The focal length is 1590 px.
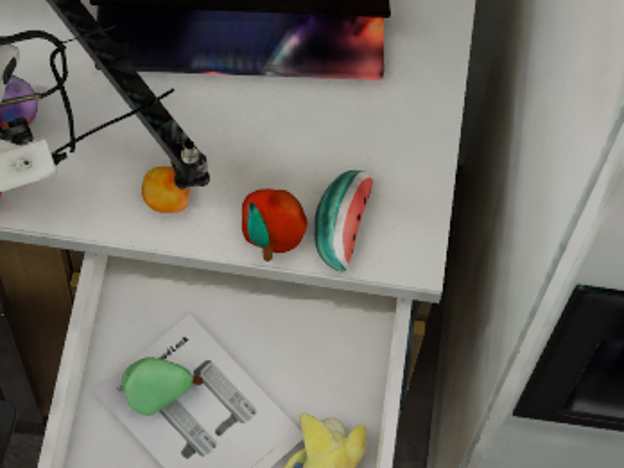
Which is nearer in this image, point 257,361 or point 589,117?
point 589,117

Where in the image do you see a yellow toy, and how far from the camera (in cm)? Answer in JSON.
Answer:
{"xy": [345, 454], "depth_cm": 187.6}

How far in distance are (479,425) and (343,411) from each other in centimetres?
16.8

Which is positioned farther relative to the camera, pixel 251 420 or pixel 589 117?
pixel 251 420

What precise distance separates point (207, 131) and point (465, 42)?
345mm

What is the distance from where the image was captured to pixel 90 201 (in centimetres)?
187.6

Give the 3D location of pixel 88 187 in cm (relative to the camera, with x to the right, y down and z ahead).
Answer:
(-25.8, -5.4, 188.4)

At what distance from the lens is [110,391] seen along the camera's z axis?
1.946 m

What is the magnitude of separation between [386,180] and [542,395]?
379 mm

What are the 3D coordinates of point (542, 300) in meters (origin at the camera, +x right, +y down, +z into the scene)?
(0.229, 0.066, 1.574)

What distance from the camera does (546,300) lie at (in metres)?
1.503

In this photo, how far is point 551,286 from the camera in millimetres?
1481

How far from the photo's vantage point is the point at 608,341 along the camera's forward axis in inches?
64.77

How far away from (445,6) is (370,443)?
1.828ft

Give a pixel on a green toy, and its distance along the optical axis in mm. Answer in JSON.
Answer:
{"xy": [151, 381], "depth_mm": 1893}

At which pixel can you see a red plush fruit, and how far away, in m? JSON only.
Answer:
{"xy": [269, 217], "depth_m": 1.802}

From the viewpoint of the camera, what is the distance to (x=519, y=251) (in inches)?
69.93

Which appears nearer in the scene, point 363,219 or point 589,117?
point 589,117

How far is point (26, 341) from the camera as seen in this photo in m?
2.260

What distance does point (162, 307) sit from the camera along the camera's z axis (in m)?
1.999
